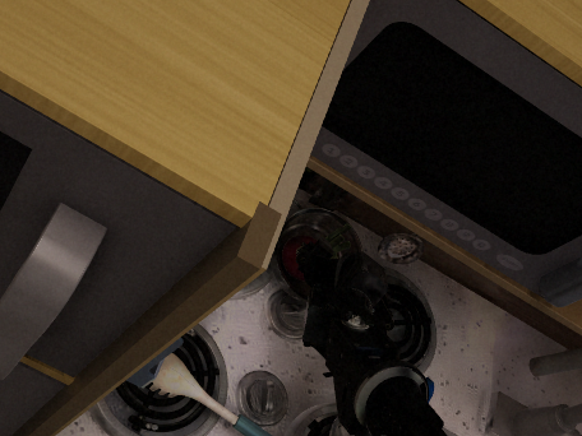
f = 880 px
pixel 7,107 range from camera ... 0.359 meters
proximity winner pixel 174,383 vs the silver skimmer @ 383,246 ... Pixel 174,383
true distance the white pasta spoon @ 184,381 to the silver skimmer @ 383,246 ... 0.254 meters
